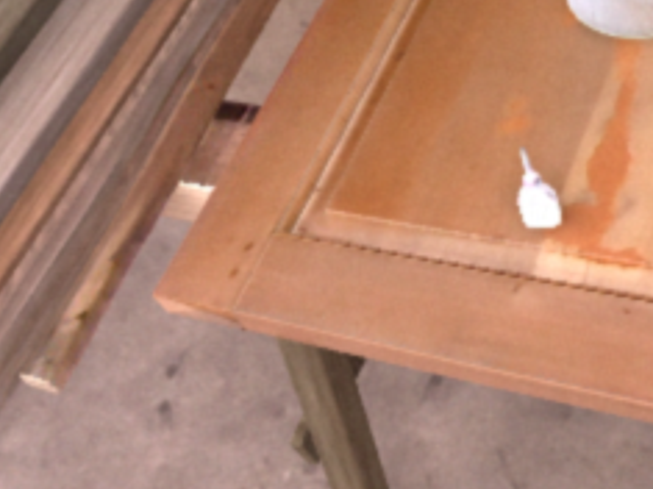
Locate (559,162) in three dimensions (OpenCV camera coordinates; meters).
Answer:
(0.228, -0.081, 0.997)

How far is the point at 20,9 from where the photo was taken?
128.0 centimetres

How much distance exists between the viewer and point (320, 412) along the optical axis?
4.895 ft

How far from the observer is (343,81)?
1162 mm

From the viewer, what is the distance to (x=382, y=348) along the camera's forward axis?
0.944 meters

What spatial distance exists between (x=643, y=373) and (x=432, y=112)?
0.393m

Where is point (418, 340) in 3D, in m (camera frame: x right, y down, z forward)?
(0.082, 0.086, 0.928)

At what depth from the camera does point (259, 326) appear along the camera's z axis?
102.5 cm

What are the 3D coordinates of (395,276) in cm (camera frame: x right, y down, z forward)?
(6.6, 3.0, 97.9)

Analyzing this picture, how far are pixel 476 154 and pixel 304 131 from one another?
0.200 meters

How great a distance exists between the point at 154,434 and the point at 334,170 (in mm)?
1047

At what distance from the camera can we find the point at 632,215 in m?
0.931

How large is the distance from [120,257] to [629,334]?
0.558 metres

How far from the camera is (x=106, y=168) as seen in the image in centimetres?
120.1

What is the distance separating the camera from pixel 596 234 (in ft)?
3.058

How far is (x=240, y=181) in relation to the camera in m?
1.125

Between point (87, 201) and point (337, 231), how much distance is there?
0.302m
